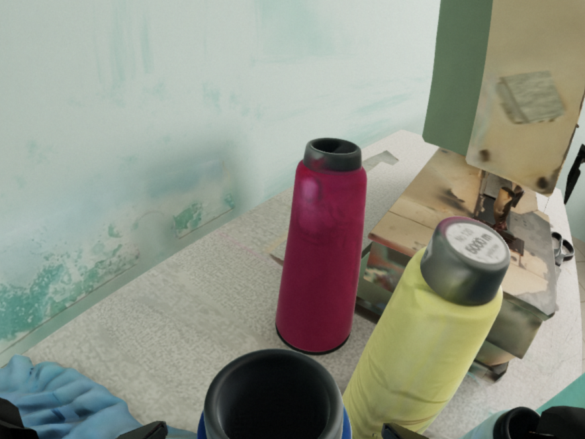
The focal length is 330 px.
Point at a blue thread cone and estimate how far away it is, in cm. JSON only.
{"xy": [273, 422], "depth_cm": 11.9}
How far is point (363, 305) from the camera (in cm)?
30.4
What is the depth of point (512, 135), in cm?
18.5
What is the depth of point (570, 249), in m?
0.396
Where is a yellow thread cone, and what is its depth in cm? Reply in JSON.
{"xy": [456, 285], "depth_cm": 11.4}
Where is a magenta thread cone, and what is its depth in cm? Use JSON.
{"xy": [317, 210], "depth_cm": 20.2}
